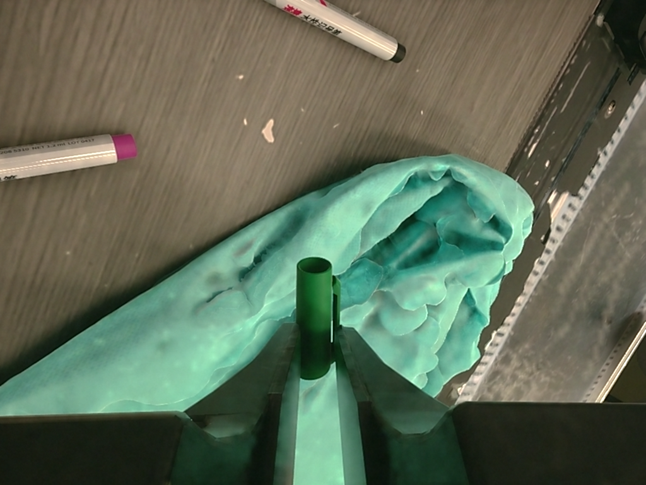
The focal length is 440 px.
As far as I can tell, the green pen cap near 308,283 is 13cm from the camera.
The spot at pixel 494,107 and the white pen near 354,28 differ in depth, and the closer of them is the white pen near 354,28.
Of the spot at pixel 267,364 and the spot at pixel 91,23, the camera is closer to the spot at pixel 267,364.
Checking the spot at pixel 153,109 against the spot at pixel 618,325, the farther from the camera turns out to be the spot at pixel 618,325.
